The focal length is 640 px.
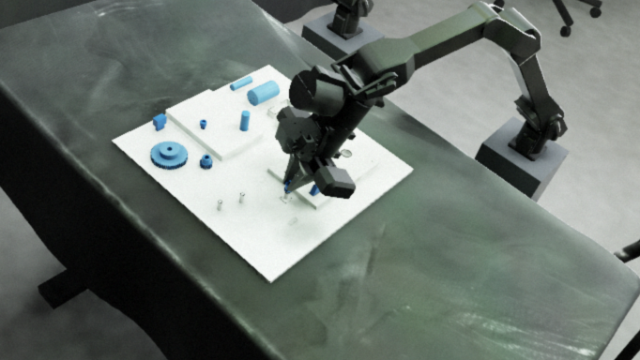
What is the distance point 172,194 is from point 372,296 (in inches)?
14.22

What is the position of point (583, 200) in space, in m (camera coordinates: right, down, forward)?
(0.988, 0.076, 2.384)

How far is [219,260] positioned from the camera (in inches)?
38.40

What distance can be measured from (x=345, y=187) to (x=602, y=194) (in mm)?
1798

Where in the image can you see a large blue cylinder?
(259,96)

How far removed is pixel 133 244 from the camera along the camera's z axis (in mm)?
1027

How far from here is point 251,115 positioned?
47.74 inches

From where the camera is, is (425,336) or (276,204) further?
(276,204)

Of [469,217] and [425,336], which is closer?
[425,336]

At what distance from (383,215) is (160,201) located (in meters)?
0.38

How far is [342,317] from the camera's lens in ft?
3.11

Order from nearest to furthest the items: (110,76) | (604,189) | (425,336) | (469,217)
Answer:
(425,336) < (469,217) < (110,76) < (604,189)

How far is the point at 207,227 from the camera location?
39.87 inches

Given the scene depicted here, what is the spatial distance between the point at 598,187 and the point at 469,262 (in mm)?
1610

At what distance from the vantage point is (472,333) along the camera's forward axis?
97.2cm

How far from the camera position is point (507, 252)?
1.10 meters

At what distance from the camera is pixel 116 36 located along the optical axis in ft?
4.31

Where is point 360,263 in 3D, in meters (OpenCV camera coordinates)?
(0.065, 0.135, 1.024)
